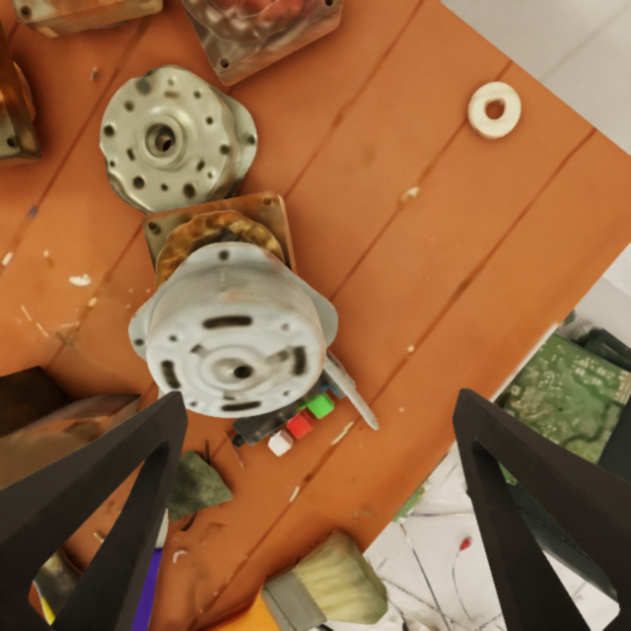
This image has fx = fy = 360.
The actual distance between the orange paint brush seen at (305, 600) and the light grey motor housing seen at (215, 311) is close to 217 millimetres.
Of the orange paint brush seen at (305, 600) and the silver motor end housing seen at (164, 94), the one nearer the lens is the silver motor end housing.
The real-world distance between the light grey strip seen at (342, 379) and the white washer seen at (486, 124) is approximately 170 millimetres.
Depth comparison of the point at (476, 516) and the white washer seen at (486, 124): the farther is the white washer seen at (486, 124).
From the camera, the point at (115, 156) is more distant than the point at (500, 425) by 111 millimetres.
The distance from the camera to the light grey motor housing seen at (215, 311) is 146 millimetres.
